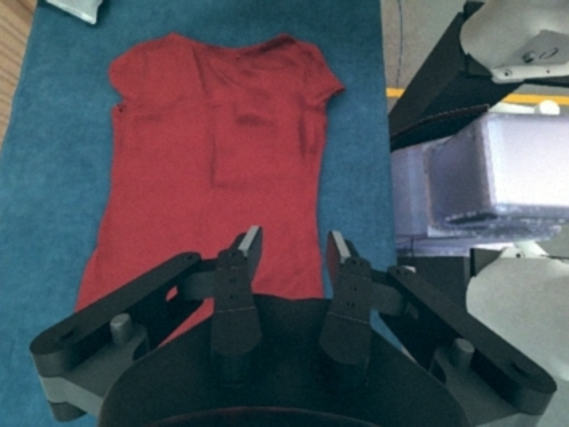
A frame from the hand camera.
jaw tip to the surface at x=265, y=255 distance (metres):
0.249
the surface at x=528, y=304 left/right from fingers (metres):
0.293 right
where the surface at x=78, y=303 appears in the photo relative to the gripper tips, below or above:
below
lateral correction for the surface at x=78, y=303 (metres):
0.349 left
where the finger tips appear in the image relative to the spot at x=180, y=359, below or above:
above
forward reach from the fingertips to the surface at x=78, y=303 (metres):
0.168
